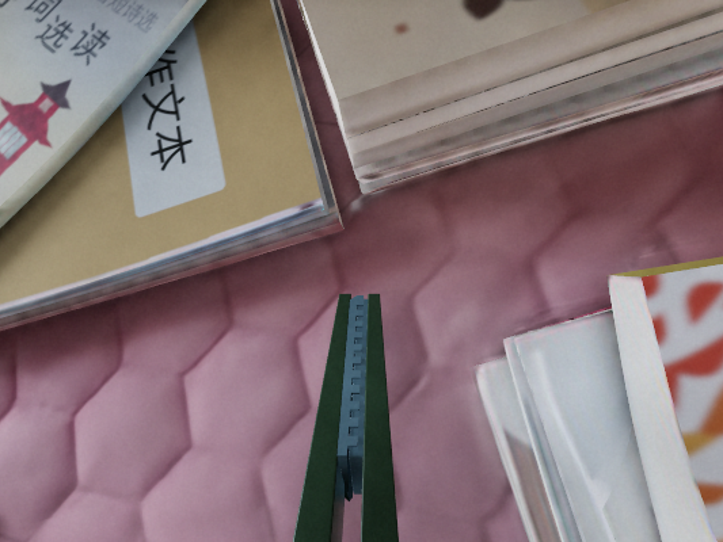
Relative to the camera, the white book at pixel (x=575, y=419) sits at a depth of 153 mm.
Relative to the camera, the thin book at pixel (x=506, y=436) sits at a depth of 170 mm.
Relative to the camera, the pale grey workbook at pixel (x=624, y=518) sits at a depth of 144 mm.
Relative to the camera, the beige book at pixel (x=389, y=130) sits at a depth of 155 mm.
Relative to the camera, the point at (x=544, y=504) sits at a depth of 161 mm.
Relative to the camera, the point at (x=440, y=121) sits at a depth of 159 mm.
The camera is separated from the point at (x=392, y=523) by 64 mm.
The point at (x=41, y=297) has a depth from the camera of 200 mm.
